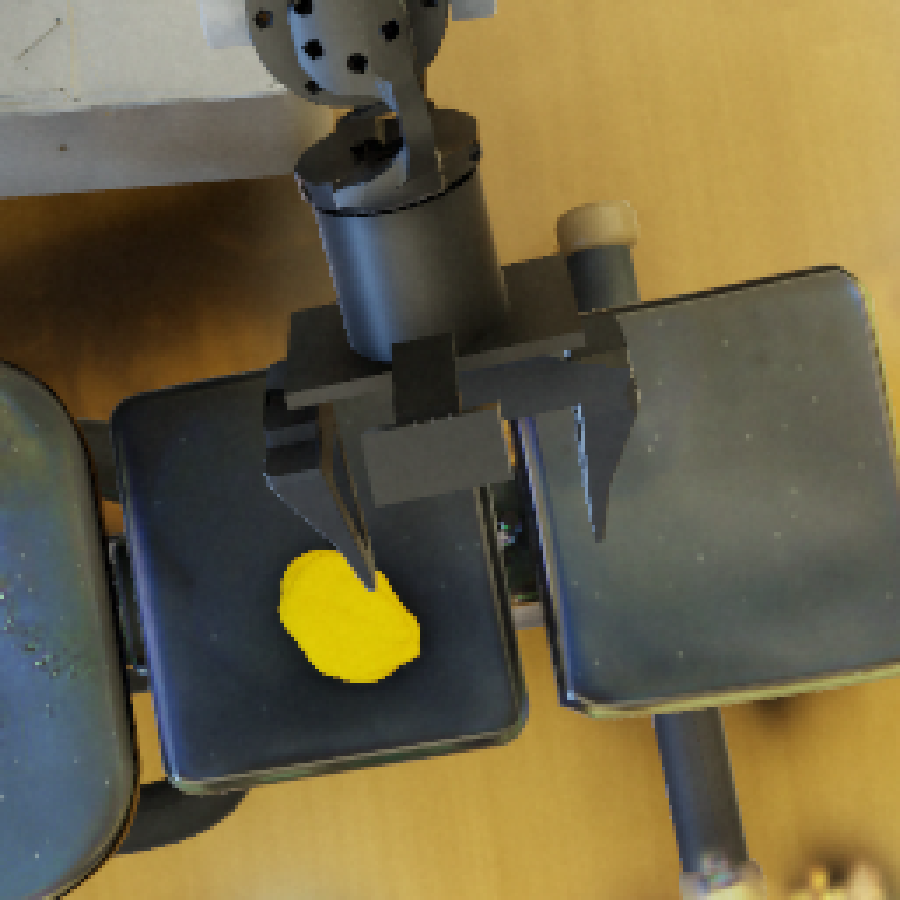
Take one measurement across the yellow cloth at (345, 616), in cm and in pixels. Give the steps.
Real size: about 8.4 cm
Opposite edges: (301, 553), (386, 675)
Apparent size = sqrt((386 - 301)^2 + (675 - 553)^2) = 149 px
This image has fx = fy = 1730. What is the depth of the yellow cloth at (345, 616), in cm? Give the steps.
Depth = focal length * real size / apparent size = 1730 * 8.4 / 149 = 97.5 cm
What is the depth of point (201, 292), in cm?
148.0
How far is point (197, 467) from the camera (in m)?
1.006
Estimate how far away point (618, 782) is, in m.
1.432
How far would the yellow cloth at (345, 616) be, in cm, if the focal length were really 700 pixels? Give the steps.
Depth = focal length * real size / apparent size = 700 * 8.4 / 149 = 39.5 cm
